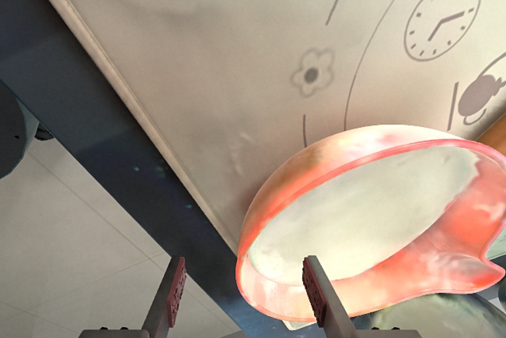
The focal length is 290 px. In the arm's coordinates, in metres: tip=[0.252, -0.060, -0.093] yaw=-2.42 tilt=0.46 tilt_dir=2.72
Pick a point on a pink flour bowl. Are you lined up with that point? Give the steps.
Pink flour bowl: at (396, 188)
Where the gripper would land: (241, 258)
Offset right in the picture ≈ 0.097 m
Offset up in the picture ≈ 0.040 m
Picture right, in the arm's axes = (cos(yaw), sin(yaw)) = (cos(-2.42), sin(-2.42)) = (-0.751, -0.661)
Picture up, in the arm's axes = (-sin(yaw), cos(yaw)) = (0.661, -0.751)
Move = offset right × picture right + offset up × picture up = 0.097 × (-0.751, -0.661) + 0.040 × (0.661, -0.751) = (-0.046, -0.094) m
New position = tip + move = (0.252, -0.060) + (-0.046, -0.094) = (0.206, -0.154) m
Distance to move = √((-0.046)² + (-0.094)²) = 0.105 m
Lined up (within 0.02 m)? 0.105 ≥ 0.02, so no
